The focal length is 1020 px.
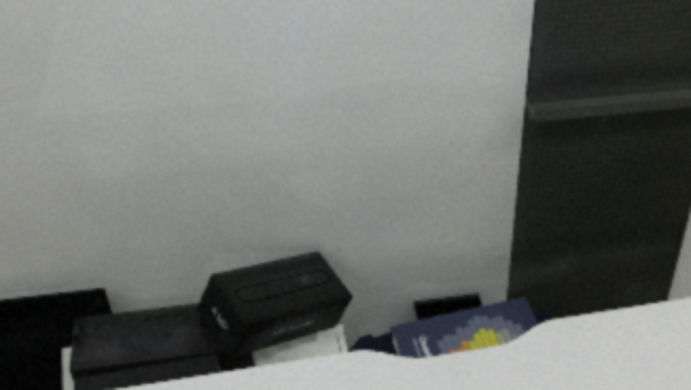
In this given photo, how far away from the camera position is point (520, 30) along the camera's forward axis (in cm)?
140.9

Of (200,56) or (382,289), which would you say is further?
(382,289)

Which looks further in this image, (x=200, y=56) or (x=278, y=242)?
(x=278, y=242)

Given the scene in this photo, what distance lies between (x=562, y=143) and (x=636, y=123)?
0.121 metres

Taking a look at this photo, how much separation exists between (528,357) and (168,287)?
614 mm

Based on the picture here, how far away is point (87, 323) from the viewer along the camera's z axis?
1.600 m

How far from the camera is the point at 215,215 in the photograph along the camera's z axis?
62.13 inches

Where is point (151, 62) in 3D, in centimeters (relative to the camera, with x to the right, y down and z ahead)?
(-24.7, -17.1, 138.7)

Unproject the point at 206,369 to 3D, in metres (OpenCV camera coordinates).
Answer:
(-0.197, 0.254, 1.519)

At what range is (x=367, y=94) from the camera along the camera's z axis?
145.6cm

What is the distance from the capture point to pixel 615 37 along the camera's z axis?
143.0 cm

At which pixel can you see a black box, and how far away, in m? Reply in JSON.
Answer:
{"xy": [246, 306], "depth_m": 1.500}

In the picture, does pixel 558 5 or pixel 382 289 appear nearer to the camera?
pixel 558 5

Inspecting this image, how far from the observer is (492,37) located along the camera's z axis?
1412 mm

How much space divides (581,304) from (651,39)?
22.61 inches

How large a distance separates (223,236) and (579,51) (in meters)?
0.609

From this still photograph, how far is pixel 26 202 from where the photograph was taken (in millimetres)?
1523

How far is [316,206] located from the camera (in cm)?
158.9
